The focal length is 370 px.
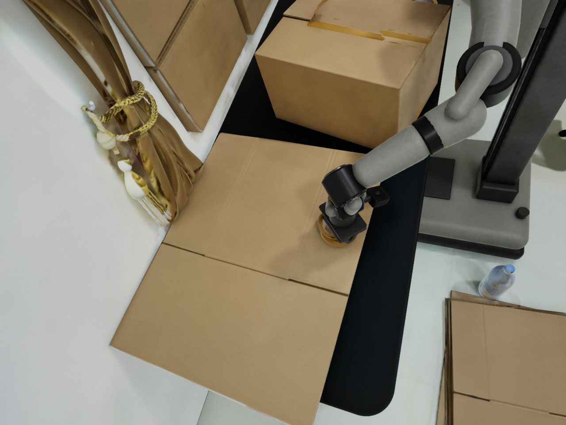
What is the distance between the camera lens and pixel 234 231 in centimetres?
101.3

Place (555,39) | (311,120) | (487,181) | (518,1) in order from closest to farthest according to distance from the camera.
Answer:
(518,1)
(555,39)
(311,120)
(487,181)

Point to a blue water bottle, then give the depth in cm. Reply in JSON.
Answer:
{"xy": [492, 290], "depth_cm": 135.3}

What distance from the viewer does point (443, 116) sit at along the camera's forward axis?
1.894 ft

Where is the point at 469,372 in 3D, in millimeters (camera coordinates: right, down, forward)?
(653, 558, 1294)

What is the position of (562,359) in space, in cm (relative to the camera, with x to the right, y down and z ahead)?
(95.2, 50.1, 125.8)

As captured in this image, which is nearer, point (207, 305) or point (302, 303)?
point (302, 303)

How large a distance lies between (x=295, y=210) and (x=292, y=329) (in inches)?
12.38

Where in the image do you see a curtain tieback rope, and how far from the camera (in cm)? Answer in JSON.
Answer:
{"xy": [110, 140], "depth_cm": 78.4}

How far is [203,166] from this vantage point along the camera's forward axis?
1149 mm

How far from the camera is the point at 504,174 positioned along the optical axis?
52.02 inches

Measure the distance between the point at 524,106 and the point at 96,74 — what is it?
109.5cm

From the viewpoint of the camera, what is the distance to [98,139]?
0.778 meters

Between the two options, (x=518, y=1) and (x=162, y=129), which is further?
(x=162, y=129)

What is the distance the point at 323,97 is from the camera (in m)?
0.991

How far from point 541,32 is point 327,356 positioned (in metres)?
0.928

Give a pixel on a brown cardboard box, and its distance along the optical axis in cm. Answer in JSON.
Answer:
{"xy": [363, 106], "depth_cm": 93.9}

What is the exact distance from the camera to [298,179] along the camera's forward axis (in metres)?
1.049

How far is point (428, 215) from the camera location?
1.469 meters

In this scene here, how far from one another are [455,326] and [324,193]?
801 mm
